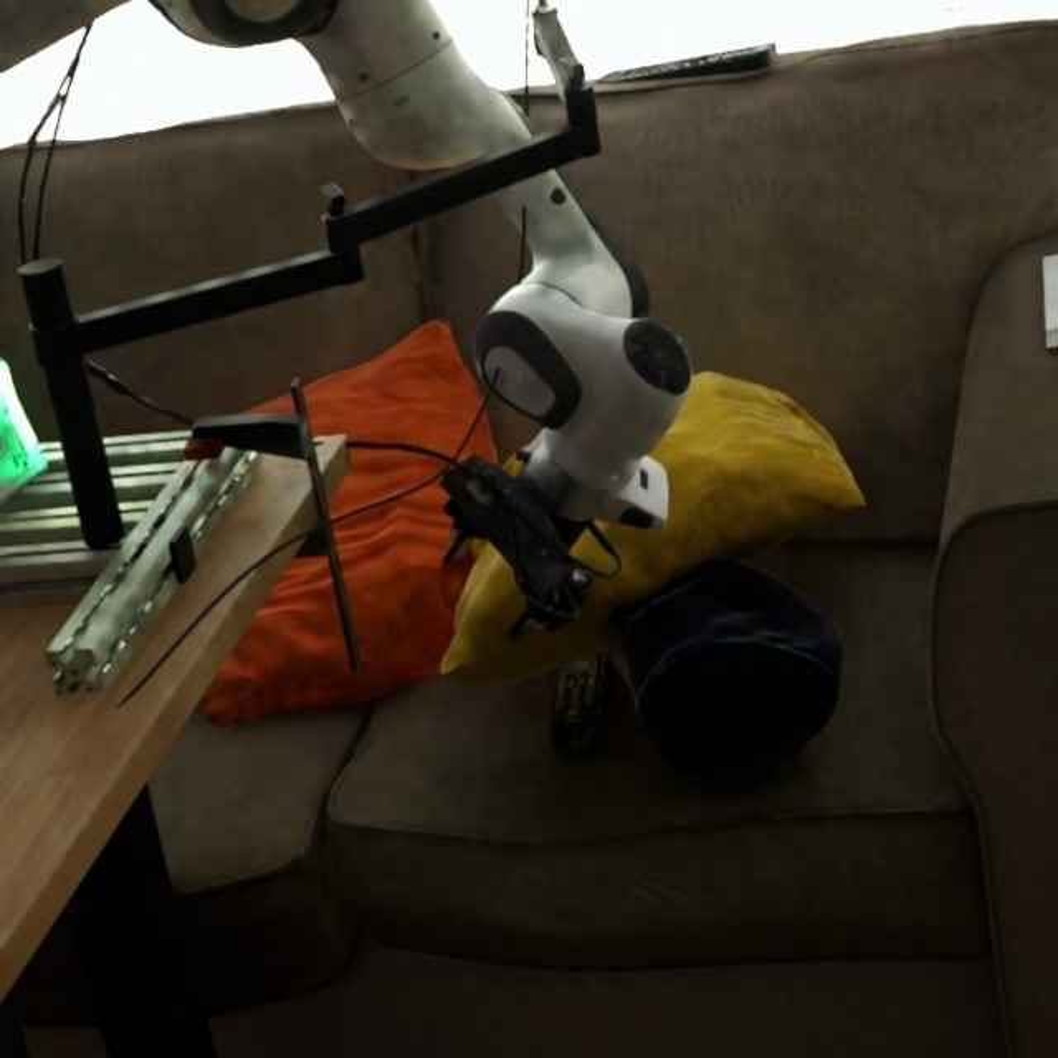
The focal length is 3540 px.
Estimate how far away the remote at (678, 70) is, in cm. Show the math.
Actual size ≈ 18.0 cm
Edges: (606, 84), (776, 53)
Size in pixels = √((776 - 606)² + (84 - 53)²) = 173 px
Depth = focal length · actual size / size in pixels = 3540 · 18.0 / 173 = 368.3 cm
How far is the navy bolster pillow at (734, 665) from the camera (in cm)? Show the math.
Actual size ≈ 19.9 cm
Edges: (638, 714), (831, 617)
Size in pixels = √((831 - 638)² + (714 - 617)²) = 216 px
Depth = focal length · actual size / size in pixels = 3540 · 19.9 / 216 = 326.1 cm
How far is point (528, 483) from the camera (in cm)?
299.7
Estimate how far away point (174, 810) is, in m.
3.29
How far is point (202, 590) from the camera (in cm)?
270.1
